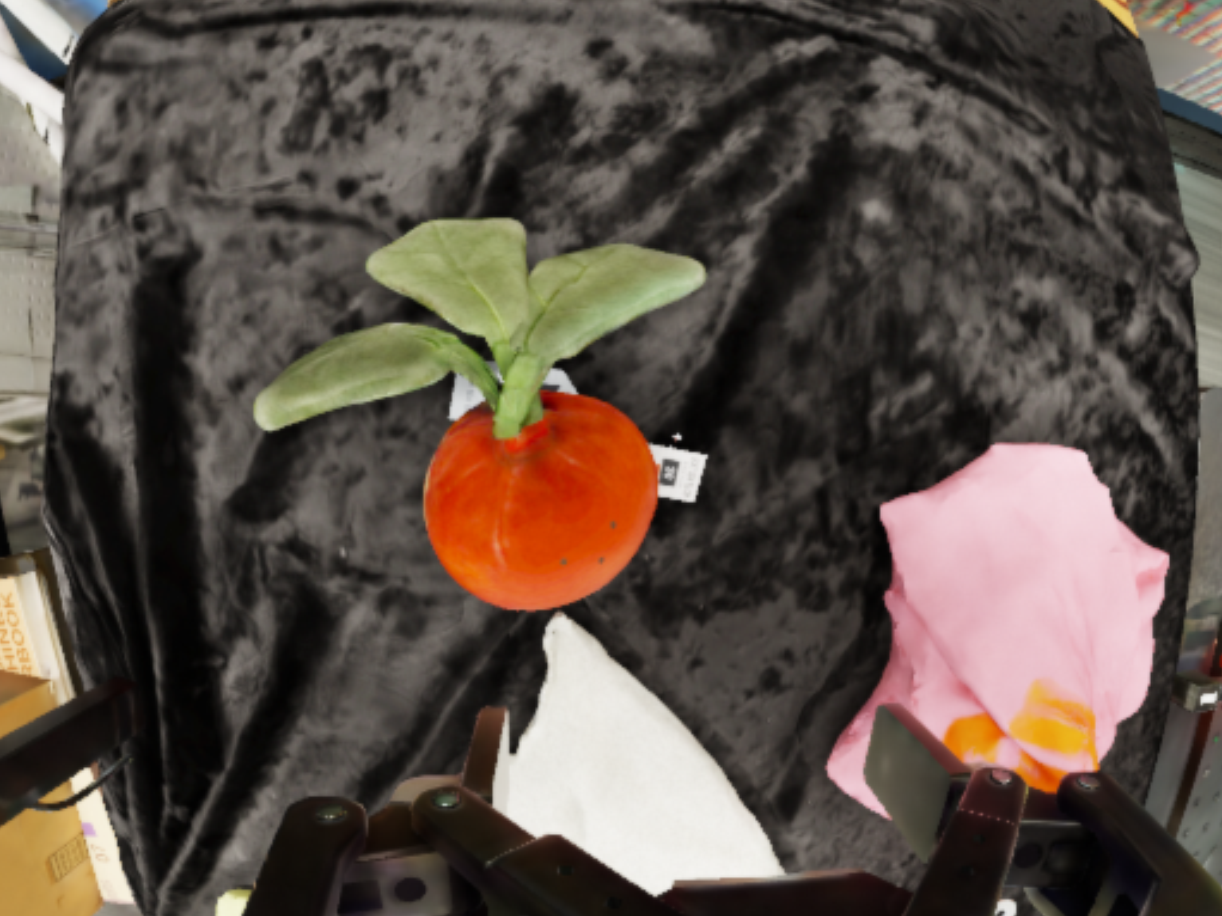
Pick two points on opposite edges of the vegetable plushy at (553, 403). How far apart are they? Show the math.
Physical size ≈ 15.1 cm
Edge pixels: (368, 256), (674, 499)
Apparent size = √((674 - 368)² + (499 - 256)²) = 391 px
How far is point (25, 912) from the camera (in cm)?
55.7
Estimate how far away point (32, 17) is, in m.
0.41
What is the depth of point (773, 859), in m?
0.29
